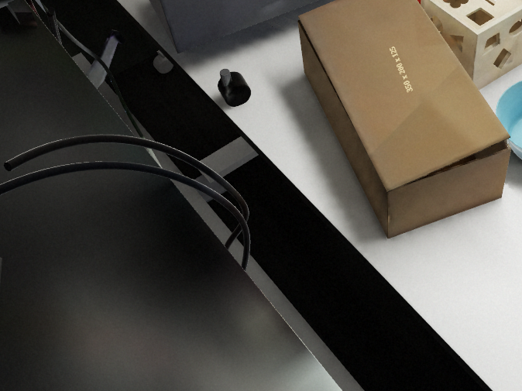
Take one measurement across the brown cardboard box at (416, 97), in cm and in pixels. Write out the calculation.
Actual size ≈ 24.6 cm
Opposite edges: (336, 138), (466, 73)
Apparent size = √((466 − 336)² + (138 − 73)²) = 145 px
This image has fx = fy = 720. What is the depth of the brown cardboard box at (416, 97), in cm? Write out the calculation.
Distance = focal length × actual size ÷ apparent size = 720 × 24.6 ÷ 145 = 122.2 cm
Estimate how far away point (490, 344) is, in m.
0.981
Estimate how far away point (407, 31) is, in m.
1.181
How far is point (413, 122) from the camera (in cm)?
106.5
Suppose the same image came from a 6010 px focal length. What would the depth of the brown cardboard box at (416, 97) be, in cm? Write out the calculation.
Distance = focal length × actual size ÷ apparent size = 6010 × 24.6 ÷ 145 = 1019.6 cm
